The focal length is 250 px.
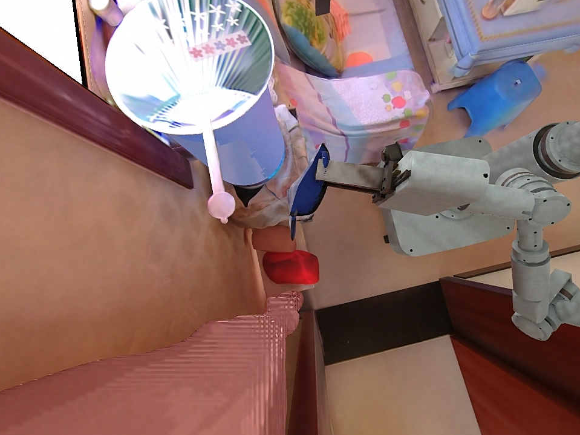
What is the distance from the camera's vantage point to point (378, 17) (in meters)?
1.177

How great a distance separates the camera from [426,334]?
51.79 inches

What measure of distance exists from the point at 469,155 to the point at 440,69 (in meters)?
0.713

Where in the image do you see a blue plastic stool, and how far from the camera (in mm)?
[485,103], 1220 mm

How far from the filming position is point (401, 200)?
0.317 metres

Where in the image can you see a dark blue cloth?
(306, 198)

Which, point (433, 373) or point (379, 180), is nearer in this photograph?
point (379, 180)

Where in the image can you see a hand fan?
(213,69)

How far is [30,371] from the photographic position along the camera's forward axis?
0.229m

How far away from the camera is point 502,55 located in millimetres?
1096

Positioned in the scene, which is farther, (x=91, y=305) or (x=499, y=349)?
(x=499, y=349)

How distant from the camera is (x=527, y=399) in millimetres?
808

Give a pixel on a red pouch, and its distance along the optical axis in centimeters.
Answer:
(279, 270), 93.4 centimeters

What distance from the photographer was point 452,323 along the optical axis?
51.09 inches

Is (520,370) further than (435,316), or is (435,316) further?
(435,316)

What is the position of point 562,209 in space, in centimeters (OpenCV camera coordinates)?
(36.4, -1.1, 28.3)

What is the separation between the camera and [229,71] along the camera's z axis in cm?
41.2

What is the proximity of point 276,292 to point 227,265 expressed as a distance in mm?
326

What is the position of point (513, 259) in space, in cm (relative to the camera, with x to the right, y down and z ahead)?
(40.2, 7.4, 39.2)

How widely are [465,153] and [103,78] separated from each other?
134.5cm

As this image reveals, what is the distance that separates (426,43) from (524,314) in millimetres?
1676
